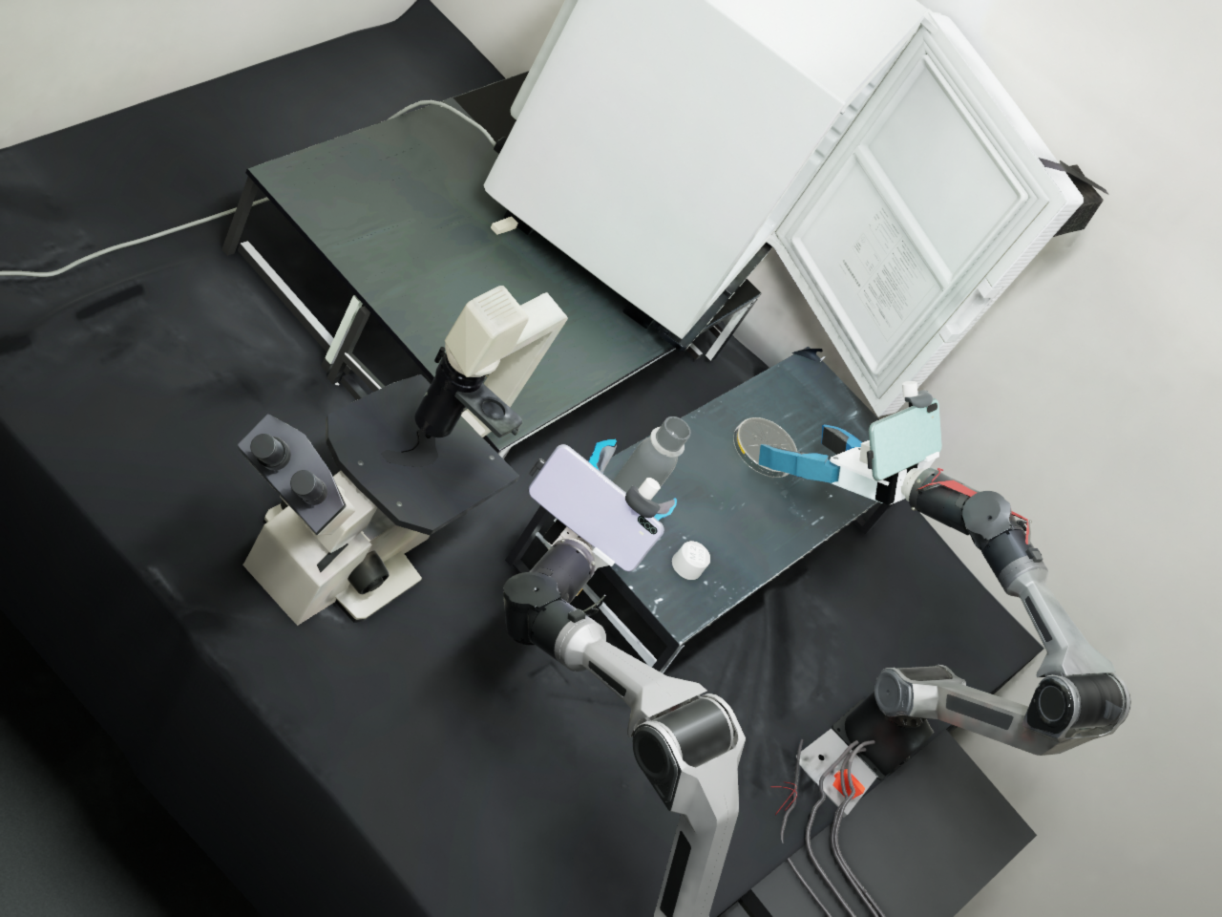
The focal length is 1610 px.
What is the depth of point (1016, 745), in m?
1.911
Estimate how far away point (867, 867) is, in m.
2.048
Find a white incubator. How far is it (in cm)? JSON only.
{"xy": [764, 159], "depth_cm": 198.3}
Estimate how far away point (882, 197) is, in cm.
222.1
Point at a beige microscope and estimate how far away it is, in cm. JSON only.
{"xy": [320, 547], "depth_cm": 185.8}
